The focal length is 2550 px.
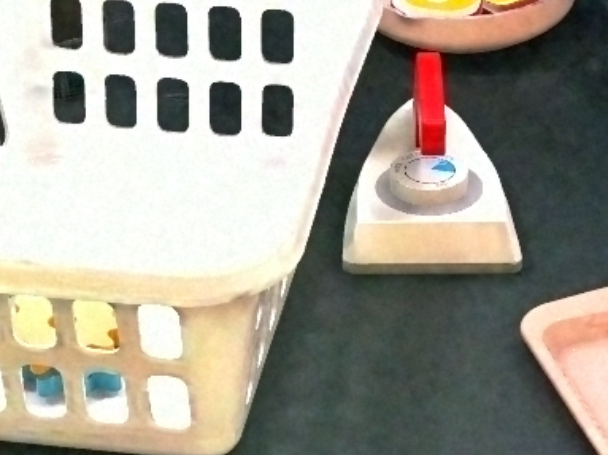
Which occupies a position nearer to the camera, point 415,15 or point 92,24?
point 92,24

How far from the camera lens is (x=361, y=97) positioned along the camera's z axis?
126.6 centimetres

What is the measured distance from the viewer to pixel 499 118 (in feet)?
4.089

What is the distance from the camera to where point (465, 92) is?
1.268 m

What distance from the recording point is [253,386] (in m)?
1.028

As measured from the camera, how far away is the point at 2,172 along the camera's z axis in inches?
46.48

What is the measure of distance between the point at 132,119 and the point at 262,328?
260 millimetres

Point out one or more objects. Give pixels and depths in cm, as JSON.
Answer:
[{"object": "white basket", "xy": [86, 197], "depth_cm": 118.1}]

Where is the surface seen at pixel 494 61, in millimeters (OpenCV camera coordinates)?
(96, -84, 1295)

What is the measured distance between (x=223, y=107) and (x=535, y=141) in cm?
15.6

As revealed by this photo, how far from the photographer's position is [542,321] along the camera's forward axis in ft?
3.525

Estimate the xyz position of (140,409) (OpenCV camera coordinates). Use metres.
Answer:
(-0.064, 0.071, 0.998)

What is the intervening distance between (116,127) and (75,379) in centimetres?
23.3

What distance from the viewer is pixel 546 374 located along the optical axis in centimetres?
104.7

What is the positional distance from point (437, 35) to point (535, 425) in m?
0.295

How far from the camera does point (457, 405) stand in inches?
41.27
